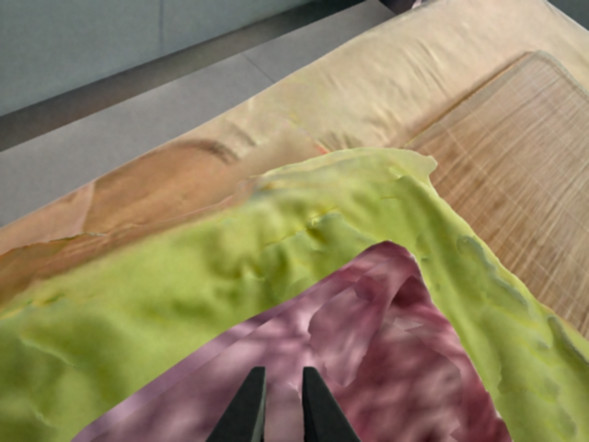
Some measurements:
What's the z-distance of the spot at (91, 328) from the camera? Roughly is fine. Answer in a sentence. The spot at (91, 328) lies at roughly 0.20 m from the camera.
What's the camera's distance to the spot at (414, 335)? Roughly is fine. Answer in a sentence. The range from the camera to the spot at (414, 335) is 0.14 m.
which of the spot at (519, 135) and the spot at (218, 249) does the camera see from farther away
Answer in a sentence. Ranking the spot at (519, 135) and the spot at (218, 249) by depth, the farther comes out as the spot at (519, 135).
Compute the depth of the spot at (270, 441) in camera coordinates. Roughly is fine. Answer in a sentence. The photo places the spot at (270, 441) at a depth of 0.09 m.
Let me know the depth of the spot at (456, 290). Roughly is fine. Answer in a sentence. Looking through the camera, the spot at (456, 290) is about 0.26 m away.
